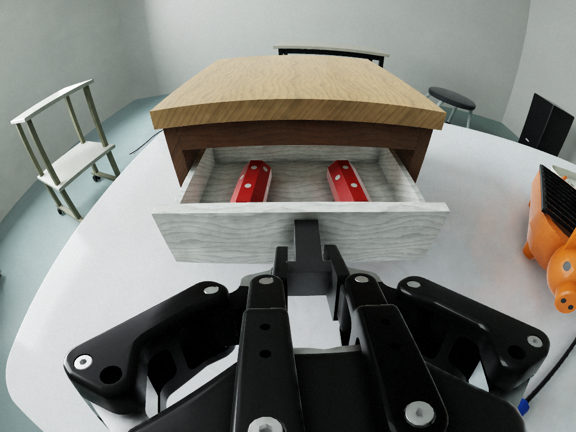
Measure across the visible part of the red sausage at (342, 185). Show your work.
Real span: about 2.3 cm
Opposite edges: (331, 191), (359, 177)
Span in pixels = sqrt((359 - 331)^2 + (191 - 177)^2) = 31 px
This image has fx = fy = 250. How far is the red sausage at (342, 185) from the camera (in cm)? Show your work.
Distance = focal length * real span / span in pixels = 250 * 2.3 / 31 = 18.5 cm
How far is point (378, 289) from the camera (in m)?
0.077
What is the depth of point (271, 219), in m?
0.125
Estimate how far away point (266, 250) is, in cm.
14.2
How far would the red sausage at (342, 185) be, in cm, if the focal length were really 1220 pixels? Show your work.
Distance = focal length * real span / span in pixels = 1220 * 2.3 / 31 = 90.5 cm
